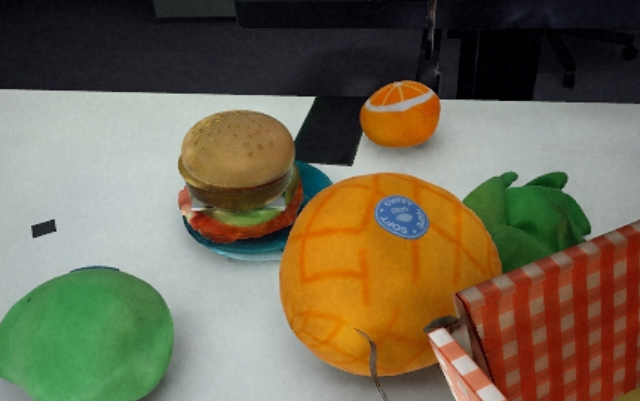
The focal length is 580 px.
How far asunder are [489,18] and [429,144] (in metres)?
0.135

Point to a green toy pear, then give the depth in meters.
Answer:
(119, 360), 0.229 meters

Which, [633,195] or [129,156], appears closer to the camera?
[633,195]

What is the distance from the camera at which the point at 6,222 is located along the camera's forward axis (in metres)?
0.385

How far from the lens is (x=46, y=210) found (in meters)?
0.393

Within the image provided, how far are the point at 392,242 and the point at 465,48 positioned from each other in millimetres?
1391

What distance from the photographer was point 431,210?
23.7 cm

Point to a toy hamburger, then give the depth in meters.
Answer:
(263,189), 0.326 meters

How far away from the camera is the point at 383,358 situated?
220 mm

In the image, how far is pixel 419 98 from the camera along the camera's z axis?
0.401 metres

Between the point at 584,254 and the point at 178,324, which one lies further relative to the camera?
the point at 178,324

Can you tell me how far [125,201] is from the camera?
0.396 m

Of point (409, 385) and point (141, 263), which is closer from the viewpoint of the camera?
point (409, 385)

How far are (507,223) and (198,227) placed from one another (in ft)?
0.563

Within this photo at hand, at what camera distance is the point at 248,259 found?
33.0cm

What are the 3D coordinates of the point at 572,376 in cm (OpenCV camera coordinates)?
(8.2, 5.7, 18.8)

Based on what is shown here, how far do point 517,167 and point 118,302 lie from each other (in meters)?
0.277

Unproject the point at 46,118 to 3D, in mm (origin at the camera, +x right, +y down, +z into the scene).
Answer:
(-240, -72, 508)

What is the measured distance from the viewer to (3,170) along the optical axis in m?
0.441
